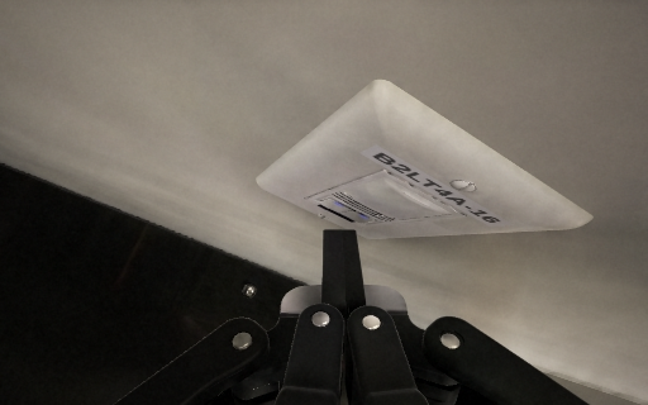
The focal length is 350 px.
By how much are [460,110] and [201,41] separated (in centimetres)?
6.3

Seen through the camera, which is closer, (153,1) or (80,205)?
(153,1)

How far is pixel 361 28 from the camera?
0.06 meters

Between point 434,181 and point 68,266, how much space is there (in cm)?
116.3

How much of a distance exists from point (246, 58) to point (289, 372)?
0.07 metres

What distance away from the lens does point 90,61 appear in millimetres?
120

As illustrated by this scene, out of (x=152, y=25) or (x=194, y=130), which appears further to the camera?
(x=194, y=130)

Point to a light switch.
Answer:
(390, 136)

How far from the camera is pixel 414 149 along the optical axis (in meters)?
0.09

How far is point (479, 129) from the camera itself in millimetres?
80

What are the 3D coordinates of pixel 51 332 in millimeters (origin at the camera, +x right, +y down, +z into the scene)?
(-733, 348, 944)

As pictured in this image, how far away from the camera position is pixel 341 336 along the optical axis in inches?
3.32

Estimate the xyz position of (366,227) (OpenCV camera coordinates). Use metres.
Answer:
(0.021, 0.012, 0.171)

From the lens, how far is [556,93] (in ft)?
0.20

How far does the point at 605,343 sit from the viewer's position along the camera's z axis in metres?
0.27

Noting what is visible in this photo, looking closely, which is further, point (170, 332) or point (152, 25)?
point (170, 332)

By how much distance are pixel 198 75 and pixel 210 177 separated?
0.405ft

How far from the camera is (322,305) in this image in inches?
3.61
